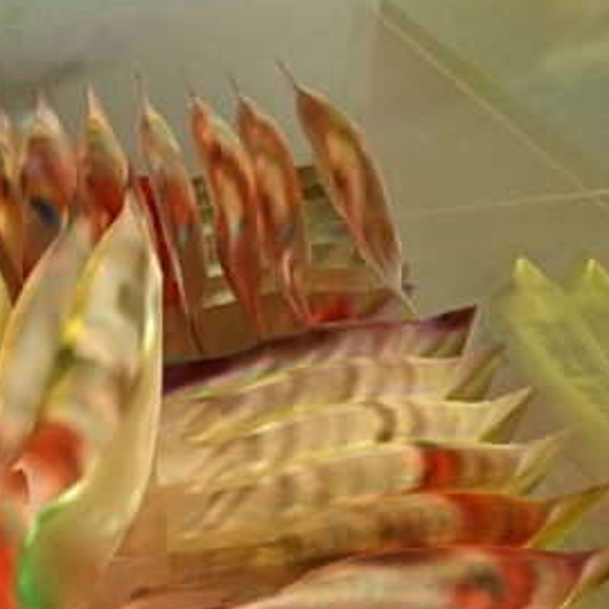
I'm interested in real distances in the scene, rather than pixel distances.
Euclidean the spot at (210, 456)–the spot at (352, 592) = 0.06 meters
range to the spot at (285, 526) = 0.21 meters
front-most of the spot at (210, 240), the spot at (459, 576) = the spot at (459, 576)
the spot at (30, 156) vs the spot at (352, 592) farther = the spot at (30, 156)
